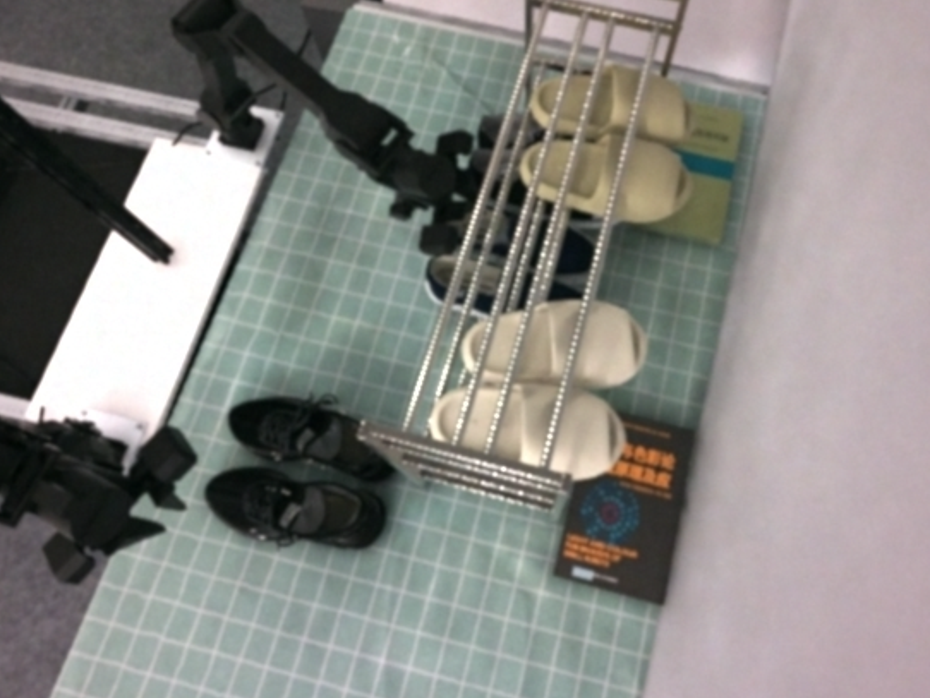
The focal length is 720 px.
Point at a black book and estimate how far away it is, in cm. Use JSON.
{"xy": [594, 549], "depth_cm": 103.9}
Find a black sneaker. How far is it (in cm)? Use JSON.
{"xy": [320, 431], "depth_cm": 102.1}
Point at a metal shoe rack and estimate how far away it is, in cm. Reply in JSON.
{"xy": [419, 460], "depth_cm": 89.2}
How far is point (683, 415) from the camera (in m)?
1.135
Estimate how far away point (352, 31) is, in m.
1.382
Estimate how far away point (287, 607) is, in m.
1.037
